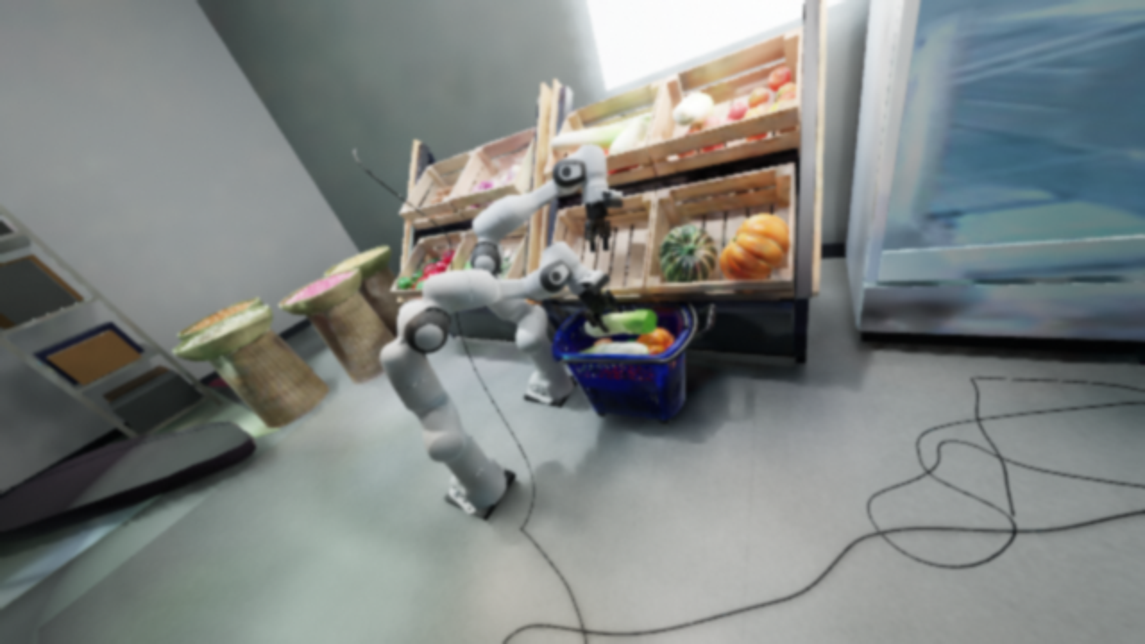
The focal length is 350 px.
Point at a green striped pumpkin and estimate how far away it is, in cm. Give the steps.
Location: (684, 263)
Endpoints: (660, 254), (717, 254)
Size in the image = 717 - 660 = 57 px
Actual size ≈ 17.7 cm
Distance = focal length · actual size / size in the image = 350 · 17.7 / 57 = 108.7 cm
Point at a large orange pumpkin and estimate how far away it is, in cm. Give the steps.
Location: (764, 240)
Endpoints: (735, 235), (778, 264)
Size in the image = √((778 - 735)² + (264 - 235)²) = 52 px
Actual size ≈ 13.8 cm
Distance = focal length · actual size / size in the image = 350 · 13.8 / 52 = 92.9 cm
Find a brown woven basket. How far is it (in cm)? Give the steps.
Location: (272, 365)
Endpoints: (217, 324), (291, 422)
Size in the image = √((291 - 217)² + (422 - 324)²) = 123 px
Actual size ≈ 65.6 cm
Distance = focal length · actual size / size in the image = 350 · 65.6 / 123 = 186.7 cm
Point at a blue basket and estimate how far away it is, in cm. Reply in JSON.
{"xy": [621, 392], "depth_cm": 119.6}
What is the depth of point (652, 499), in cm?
102.9
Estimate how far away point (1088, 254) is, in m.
0.85
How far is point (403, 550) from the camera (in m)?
1.14
